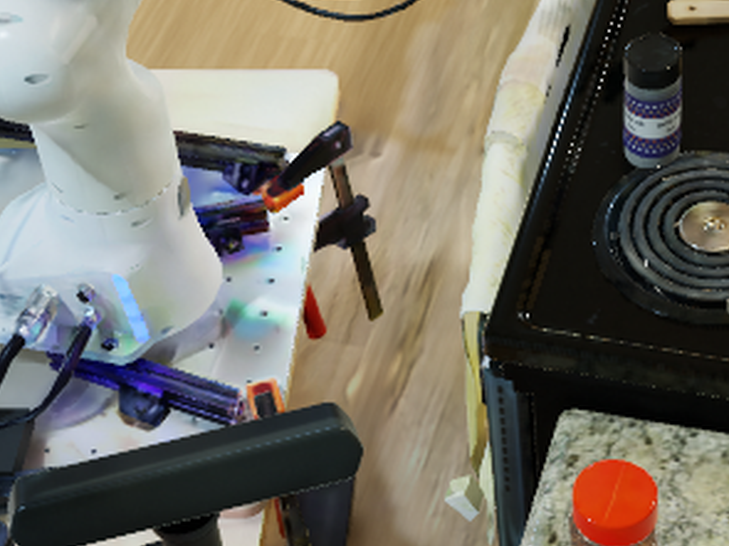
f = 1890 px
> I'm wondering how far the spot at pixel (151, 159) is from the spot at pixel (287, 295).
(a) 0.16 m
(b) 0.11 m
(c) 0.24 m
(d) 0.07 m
c
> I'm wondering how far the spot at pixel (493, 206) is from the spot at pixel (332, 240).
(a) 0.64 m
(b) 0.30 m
b
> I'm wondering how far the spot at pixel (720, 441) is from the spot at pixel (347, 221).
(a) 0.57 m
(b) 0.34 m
a
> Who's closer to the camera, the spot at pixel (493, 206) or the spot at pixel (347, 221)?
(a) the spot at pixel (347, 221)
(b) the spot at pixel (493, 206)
b
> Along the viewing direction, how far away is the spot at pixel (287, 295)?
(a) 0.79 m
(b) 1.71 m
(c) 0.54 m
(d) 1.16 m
b
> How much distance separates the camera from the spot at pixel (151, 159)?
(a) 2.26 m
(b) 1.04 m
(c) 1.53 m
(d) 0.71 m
c
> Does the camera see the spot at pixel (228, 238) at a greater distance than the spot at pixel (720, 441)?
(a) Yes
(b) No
a
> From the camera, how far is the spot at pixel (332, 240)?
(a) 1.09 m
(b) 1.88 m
b
